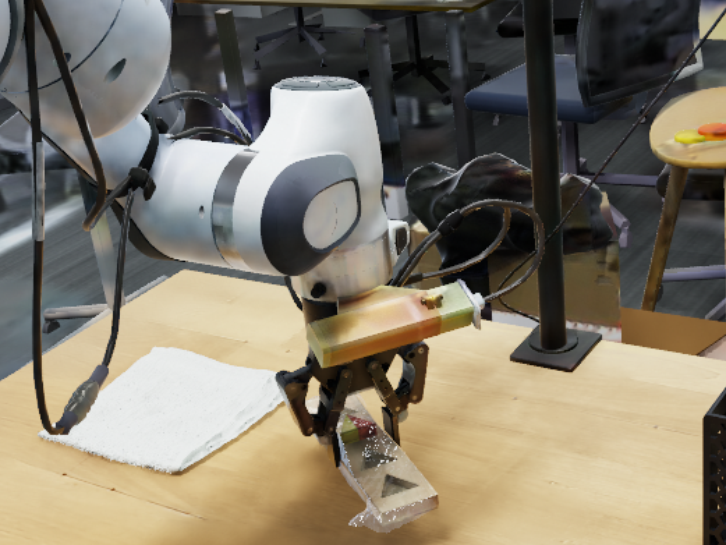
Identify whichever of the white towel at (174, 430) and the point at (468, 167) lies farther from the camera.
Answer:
point at (468, 167)
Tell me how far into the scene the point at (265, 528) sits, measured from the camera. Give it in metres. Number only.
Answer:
1.10
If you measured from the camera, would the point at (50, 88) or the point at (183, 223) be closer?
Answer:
point at (50, 88)
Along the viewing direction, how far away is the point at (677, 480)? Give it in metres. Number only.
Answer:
1.09
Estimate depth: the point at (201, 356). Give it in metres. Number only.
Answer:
1.42
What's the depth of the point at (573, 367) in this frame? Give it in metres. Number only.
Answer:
1.29
